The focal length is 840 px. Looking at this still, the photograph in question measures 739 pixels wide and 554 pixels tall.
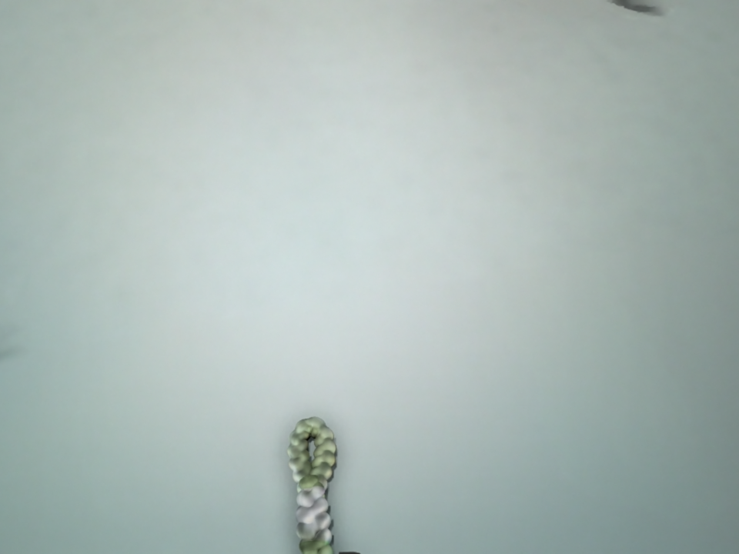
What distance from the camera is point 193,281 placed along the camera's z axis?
0.520ft

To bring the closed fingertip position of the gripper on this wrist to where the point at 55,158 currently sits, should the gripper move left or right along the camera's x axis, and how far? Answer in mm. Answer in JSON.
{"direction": "left", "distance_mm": 60}

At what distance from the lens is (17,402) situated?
0.480 feet

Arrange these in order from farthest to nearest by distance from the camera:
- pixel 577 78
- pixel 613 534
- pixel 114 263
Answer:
pixel 577 78 > pixel 114 263 > pixel 613 534

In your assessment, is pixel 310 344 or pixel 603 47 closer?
pixel 310 344

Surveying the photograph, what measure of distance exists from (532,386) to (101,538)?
0.08 metres

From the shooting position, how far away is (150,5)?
0.625ft

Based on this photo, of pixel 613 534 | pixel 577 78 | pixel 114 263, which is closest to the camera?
pixel 613 534

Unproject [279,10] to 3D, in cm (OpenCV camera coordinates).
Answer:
(-2.1, -6.1, 19.1)

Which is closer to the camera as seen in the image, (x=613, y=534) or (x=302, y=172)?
(x=613, y=534)

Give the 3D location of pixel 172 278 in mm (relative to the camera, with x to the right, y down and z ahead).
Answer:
(-38, 0, 159)

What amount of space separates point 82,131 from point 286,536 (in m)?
0.09

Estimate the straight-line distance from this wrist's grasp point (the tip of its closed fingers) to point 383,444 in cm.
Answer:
4.0

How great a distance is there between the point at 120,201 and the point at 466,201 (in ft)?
0.23

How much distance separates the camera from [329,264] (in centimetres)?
16.1

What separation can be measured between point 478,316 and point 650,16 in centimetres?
8.7

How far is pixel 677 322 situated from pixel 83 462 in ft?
0.36

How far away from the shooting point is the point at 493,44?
7.38 inches

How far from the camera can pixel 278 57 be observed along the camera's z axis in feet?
0.60

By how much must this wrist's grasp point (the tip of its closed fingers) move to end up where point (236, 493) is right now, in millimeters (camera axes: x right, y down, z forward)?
(-18, -5, 32)

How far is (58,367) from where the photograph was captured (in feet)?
0.49

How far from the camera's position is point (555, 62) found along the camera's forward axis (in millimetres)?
185

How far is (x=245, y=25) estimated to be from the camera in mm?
188

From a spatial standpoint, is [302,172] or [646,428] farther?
[302,172]

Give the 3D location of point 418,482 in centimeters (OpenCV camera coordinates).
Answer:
(0.8, 3.5, 14.2)
